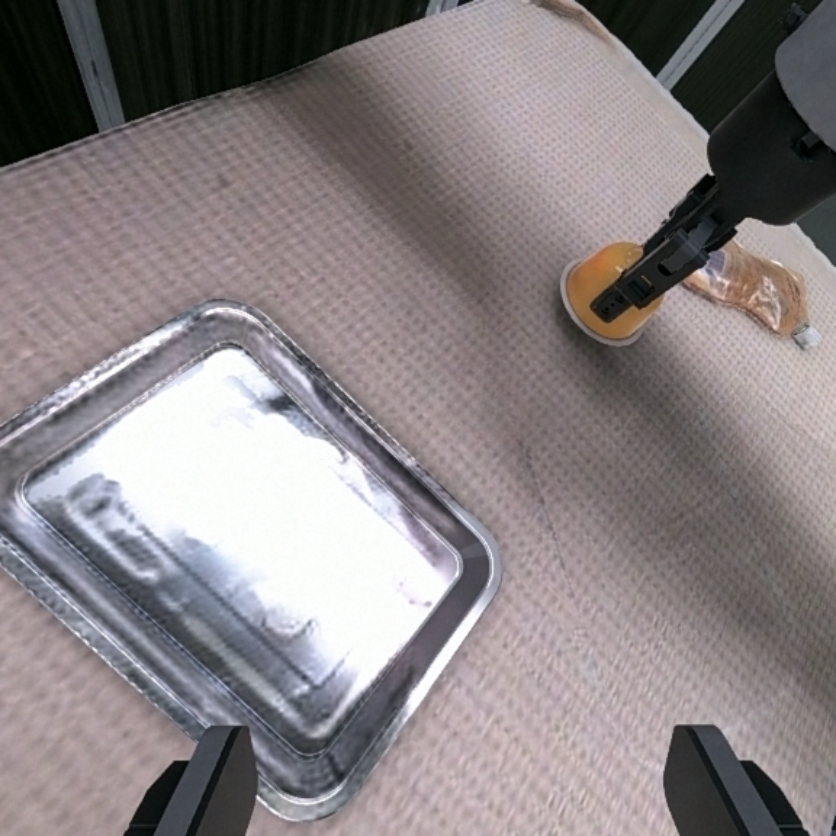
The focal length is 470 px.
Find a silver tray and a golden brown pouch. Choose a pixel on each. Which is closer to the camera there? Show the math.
Silver tray: pixel (312, 613), depth ≈ 26.7 cm
Golden brown pouch: pixel (775, 306), depth ≈ 51.0 cm
Compare the depths: 26.7 < 51.0
Answer: silver tray
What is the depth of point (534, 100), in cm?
50.7
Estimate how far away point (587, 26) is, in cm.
60.0
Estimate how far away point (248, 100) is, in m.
0.371
